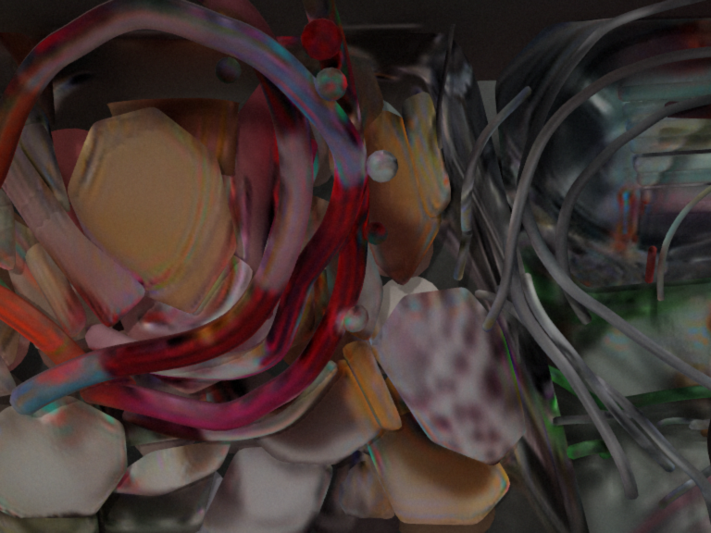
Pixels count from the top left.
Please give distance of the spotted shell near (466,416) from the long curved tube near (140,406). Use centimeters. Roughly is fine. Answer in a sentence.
The Euclidean distance from the spotted shell near (466,416) to the long curved tube near (140,406) measures 10 centimeters.
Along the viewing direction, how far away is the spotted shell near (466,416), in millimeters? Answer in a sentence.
Seen from the camera, the spotted shell near (466,416) lies at a depth of 340 millimeters.
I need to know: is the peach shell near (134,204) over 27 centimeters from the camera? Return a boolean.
True
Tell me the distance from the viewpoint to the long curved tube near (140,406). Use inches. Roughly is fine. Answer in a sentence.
From where the picture was taken, the long curved tube near (140,406) is about 13 inches away.
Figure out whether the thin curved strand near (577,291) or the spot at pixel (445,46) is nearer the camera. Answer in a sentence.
Between the spot at pixel (445,46) and the thin curved strand near (577,291), the one closer to the camera is the thin curved strand near (577,291).
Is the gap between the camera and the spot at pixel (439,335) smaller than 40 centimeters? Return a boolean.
True
